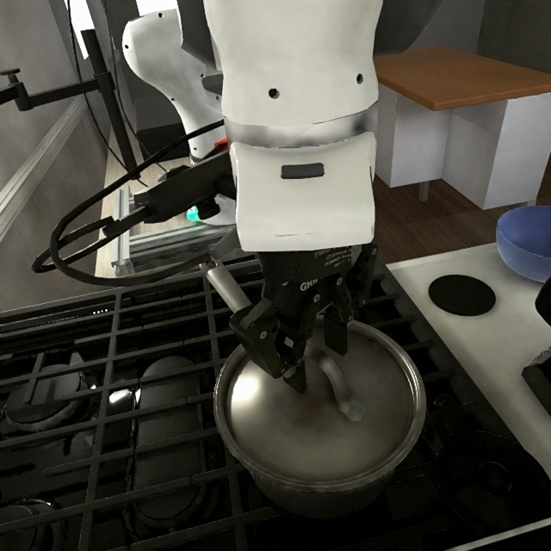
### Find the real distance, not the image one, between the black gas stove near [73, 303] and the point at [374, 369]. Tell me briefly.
52.6 cm

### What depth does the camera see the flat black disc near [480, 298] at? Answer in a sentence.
It's roughly 64.6 cm from the lens.

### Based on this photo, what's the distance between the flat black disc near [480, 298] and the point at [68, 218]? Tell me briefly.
Around 59.7 cm.

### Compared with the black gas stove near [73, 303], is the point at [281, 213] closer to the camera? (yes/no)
Yes

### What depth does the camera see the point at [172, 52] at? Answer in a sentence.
It's roughly 68.4 cm from the lens.

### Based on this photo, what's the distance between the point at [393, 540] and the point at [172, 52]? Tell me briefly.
Roughly 73.8 cm in a straight line.

